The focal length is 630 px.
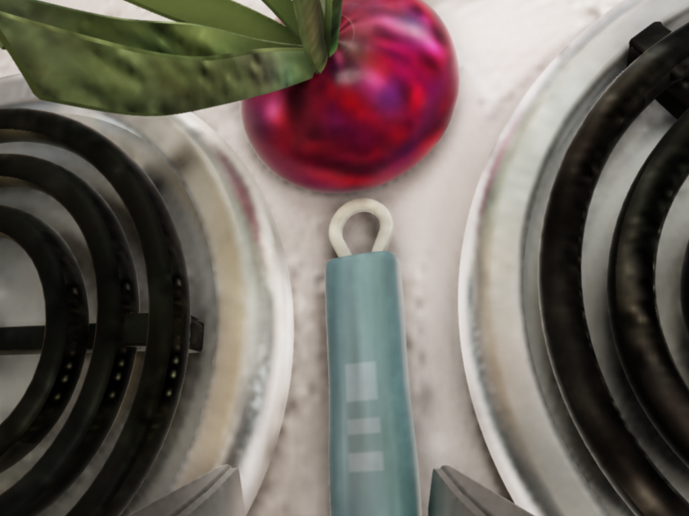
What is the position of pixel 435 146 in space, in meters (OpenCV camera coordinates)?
(0.019, -0.023, 0.130)

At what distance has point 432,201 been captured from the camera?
12.6 centimetres

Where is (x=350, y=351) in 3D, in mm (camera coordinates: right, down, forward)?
(1, 17, 111)

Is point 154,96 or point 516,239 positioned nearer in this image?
point 154,96

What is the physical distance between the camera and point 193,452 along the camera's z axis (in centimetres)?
11.3

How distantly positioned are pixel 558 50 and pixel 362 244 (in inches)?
2.21

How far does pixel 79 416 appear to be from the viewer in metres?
0.113

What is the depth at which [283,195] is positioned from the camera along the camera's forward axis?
0.136 m

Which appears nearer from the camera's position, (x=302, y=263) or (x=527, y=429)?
(x=527, y=429)

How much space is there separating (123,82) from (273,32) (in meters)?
0.047

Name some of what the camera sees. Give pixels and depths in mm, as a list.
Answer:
- purple onion [330,124]: 120 mm

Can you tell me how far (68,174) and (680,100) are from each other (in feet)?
0.384

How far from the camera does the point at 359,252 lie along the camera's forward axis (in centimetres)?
12.8

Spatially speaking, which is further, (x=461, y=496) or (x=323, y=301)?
(x=323, y=301)

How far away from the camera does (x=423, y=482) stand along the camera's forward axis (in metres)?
0.113

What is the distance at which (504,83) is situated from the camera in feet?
0.424

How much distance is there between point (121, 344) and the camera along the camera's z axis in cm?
11.7

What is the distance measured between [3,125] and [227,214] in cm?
5.7
